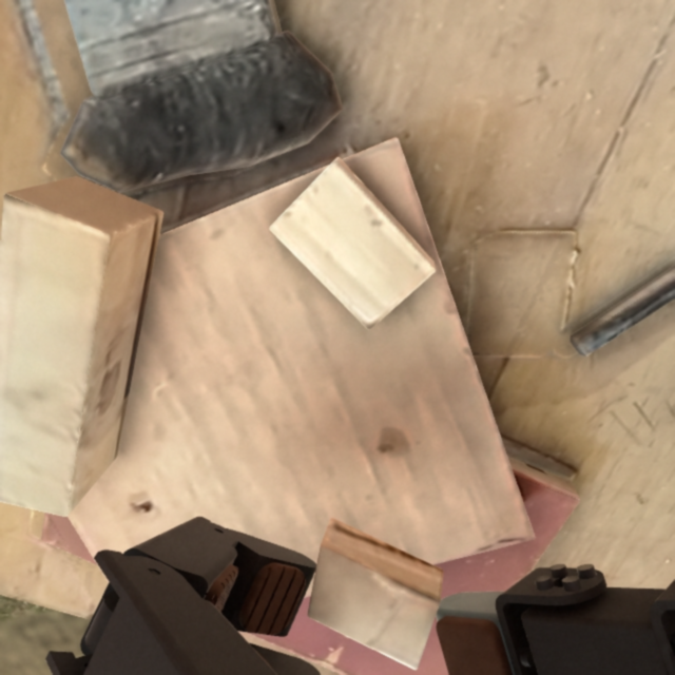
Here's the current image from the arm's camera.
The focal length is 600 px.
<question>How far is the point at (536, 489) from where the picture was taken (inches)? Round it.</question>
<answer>The point at (536, 489) is at a depth of 8 in.</answer>
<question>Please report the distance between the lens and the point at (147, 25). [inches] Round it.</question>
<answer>The camera depth at the point at (147, 25) is 7 in.</answer>
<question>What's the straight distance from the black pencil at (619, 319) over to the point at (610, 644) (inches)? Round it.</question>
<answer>The vector from the black pencil at (619, 319) to the point at (610, 644) has a length of 4 in.</answer>
